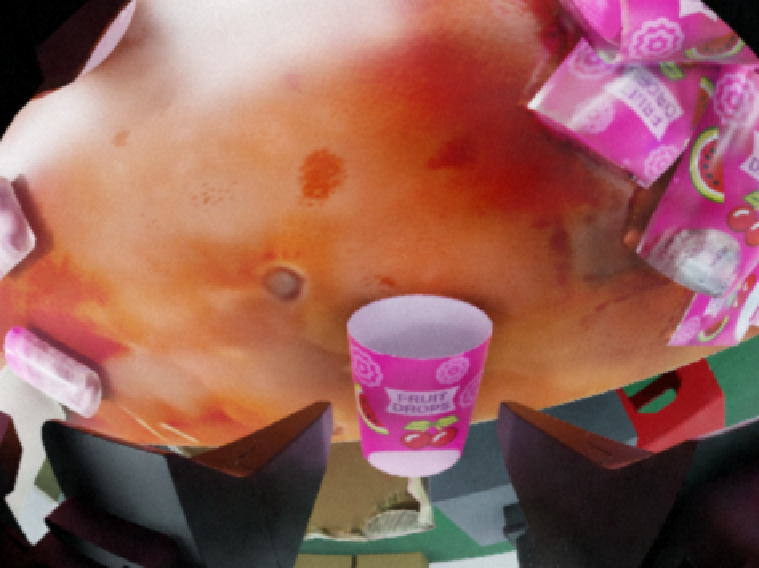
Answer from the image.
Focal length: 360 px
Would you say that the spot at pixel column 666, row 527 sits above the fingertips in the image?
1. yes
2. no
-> 2
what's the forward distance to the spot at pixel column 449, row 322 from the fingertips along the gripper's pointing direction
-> 0.6 inches
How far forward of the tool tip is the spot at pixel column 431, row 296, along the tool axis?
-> 0.5 inches
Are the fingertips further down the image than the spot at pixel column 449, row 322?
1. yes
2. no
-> 1
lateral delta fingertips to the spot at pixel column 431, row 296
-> 0.2 inches right
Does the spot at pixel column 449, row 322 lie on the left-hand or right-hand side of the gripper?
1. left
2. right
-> 2
